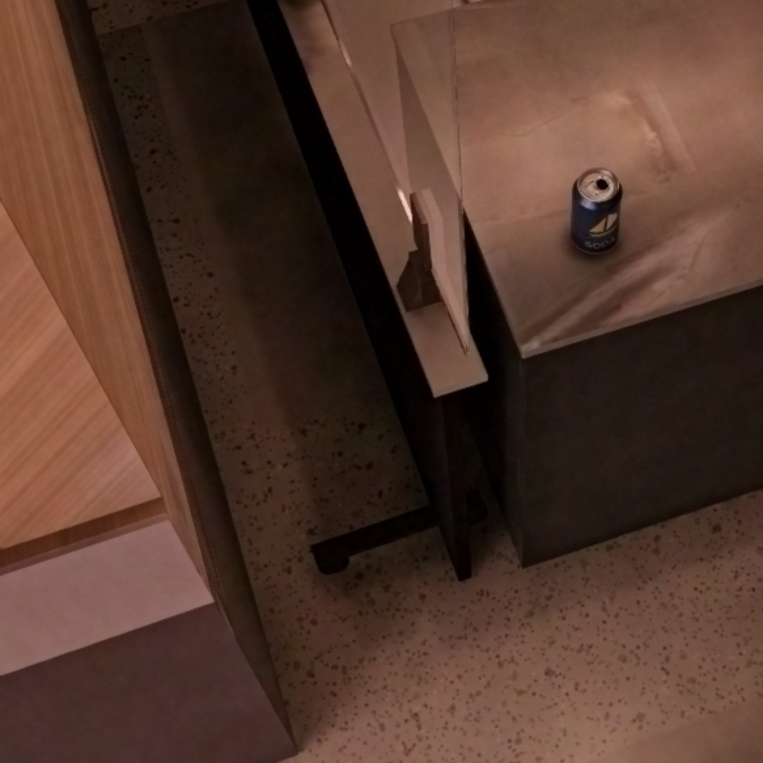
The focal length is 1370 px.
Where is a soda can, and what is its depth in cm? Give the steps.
Pixel: (588, 194)
Opposite edges: (572, 209), (620, 211)
Span in the image = sqrt((620 - 572)^2 + (211 - 209)^2) = 48 px
Real span: about 6.3 cm
Distance = focal length * real span / span in the image = 1370 * 6.3 / 48 = 179.8 cm
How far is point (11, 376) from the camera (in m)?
1.193
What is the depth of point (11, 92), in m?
1.268
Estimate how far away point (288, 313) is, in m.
2.823
